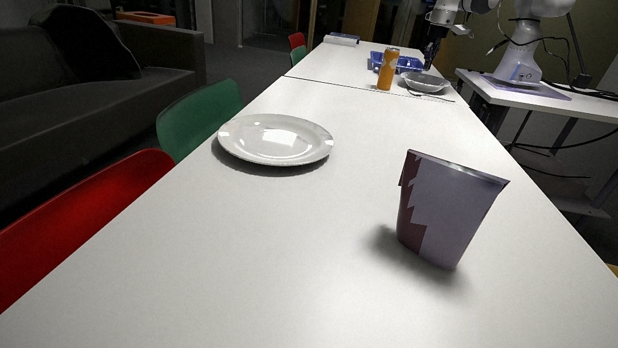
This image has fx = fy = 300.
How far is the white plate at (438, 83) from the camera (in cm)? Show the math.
Physical span ≈ 18.7 cm
Edges: (402, 77), (447, 86)
Apparent span = √((447 - 402)² + (86 - 77)²) = 46 px
Distance = focal length · physical span / apparent span = 300 · 18.7 / 46 = 122.0 cm
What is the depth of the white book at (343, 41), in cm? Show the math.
Physical span ≈ 23.4 cm
Edges: (323, 38), (356, 43)
Apparent span = √((356 - 323)² + (43 - 38)²) = 33 px
Distance = focal length · physical span / apparent span = 300 · 23.4 / 33 = 212.7 cm
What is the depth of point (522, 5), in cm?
131.1
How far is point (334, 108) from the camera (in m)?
0.944
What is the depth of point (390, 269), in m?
0.404
